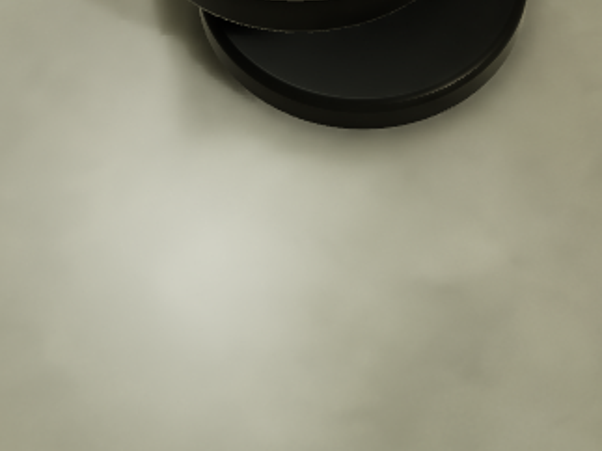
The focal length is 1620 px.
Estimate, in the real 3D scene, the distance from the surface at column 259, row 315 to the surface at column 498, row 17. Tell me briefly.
It's about 0.182 m.
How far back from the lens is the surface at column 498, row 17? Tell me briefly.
I'd say 0.762 m.
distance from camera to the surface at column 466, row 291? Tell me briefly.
0.724 m from the camera.
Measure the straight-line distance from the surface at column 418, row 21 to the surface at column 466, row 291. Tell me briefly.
Looks like 0.133 m.
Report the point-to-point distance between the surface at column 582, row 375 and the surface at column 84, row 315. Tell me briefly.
approx 0.221 m
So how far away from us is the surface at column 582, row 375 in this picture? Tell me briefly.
Approximately 0.704 m.
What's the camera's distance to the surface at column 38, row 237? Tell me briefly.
Roughly 0.742 m from the viewpoint.
